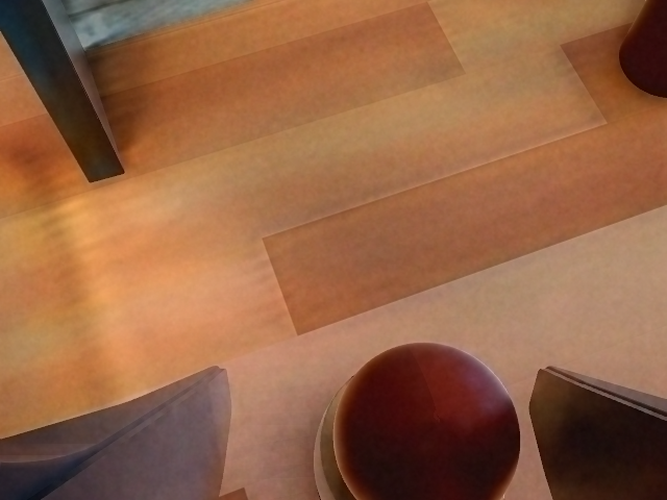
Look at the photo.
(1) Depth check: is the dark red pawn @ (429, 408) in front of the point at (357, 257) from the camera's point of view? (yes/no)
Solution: Yes.
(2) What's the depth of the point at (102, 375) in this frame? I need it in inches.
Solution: 7.2 in.
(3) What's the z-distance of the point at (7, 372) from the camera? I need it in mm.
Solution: 183 mm.
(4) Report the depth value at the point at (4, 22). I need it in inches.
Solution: 5.9 in.
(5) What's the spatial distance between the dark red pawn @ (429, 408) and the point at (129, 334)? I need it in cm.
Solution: 10.3 cm.
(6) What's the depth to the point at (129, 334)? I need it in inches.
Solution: 7.4 in.
